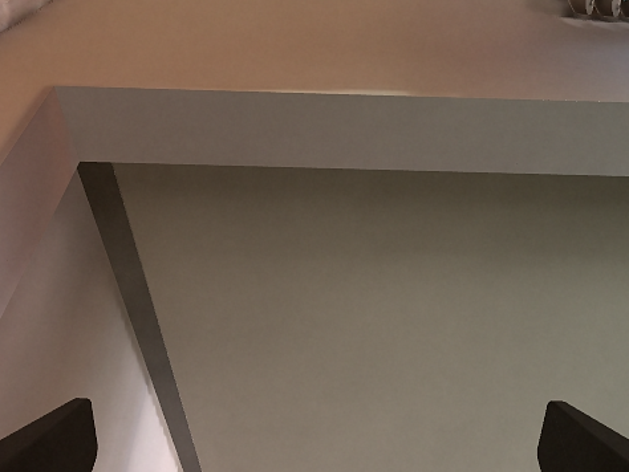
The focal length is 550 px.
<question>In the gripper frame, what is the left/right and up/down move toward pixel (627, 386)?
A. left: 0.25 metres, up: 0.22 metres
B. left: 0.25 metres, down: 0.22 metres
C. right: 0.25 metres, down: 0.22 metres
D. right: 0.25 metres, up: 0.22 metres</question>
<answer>C. right: 0.25 metres, down: 0.22 metres</answer>
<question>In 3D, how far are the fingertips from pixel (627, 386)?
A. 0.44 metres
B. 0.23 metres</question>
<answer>A. 0.44 metres</answer>
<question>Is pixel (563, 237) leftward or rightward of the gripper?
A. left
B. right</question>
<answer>B. right</answer>
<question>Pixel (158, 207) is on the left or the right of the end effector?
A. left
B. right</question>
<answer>A. left</answer>
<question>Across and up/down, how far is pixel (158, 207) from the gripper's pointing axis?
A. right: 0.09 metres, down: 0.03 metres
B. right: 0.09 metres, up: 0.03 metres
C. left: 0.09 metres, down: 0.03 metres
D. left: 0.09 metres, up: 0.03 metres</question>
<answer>C. left: 0.09 metres, down: 0.03 metres</answer>
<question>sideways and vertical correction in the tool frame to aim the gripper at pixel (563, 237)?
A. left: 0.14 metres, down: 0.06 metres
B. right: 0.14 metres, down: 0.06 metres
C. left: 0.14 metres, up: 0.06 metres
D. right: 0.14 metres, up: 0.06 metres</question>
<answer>B. right: 0.14 metres, down: 0.06 metres</answer>
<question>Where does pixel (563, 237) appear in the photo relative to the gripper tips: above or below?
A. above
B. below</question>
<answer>A. above</answer>
